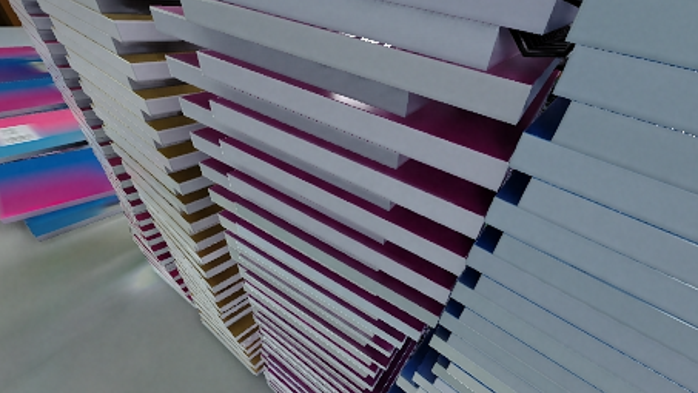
From the camera's viewpoint, the farther of the notebook at pixel <313, 248> and pixel <130, 83> is pixel <130, 83>.
The z-distance from the camera to pixel <238, 310> is 21.8 centimetres.
Pixel <228, 214> has a depth from the camera of 13.0 centimetres.
